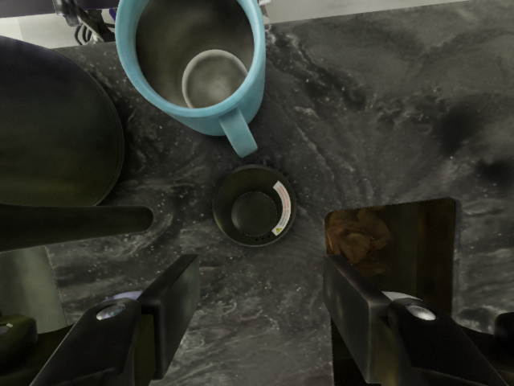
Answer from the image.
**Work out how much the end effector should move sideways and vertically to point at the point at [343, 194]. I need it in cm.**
Right 8.7 cm, up 2.8 cm

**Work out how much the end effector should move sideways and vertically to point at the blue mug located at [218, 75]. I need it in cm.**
Left 3.8 cm, up 13.8 cm

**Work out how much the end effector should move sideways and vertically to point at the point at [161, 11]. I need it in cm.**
Left 6.1 cm, up 14.6 cm

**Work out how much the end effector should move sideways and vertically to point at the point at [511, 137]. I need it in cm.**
Right 24.9 cm, up 8.4 cm

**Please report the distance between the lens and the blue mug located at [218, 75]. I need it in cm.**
18.9 cm

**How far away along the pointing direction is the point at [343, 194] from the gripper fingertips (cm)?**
12.0 cm

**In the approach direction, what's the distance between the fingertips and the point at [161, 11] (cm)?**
4.2 cm

